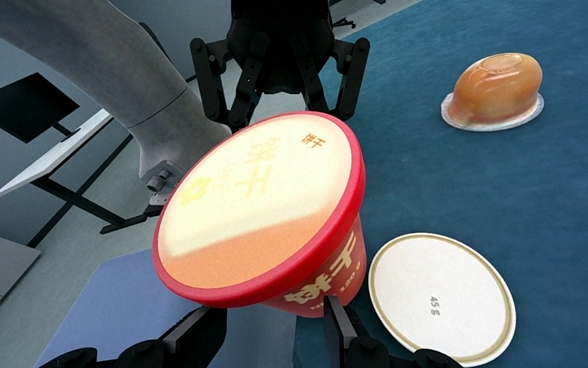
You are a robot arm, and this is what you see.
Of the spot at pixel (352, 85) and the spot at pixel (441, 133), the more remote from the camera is the spot at pixel (441, 133).
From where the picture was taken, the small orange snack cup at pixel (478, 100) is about 0.221 m away.
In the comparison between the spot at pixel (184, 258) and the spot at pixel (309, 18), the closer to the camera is the spot at pixel (184, 258).
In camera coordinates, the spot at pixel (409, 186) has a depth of 0.227 m.
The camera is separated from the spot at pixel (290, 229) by 0.079 m.
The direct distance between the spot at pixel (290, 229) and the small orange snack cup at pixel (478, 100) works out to 0.264 m.
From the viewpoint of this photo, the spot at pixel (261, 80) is 0.162 m away.
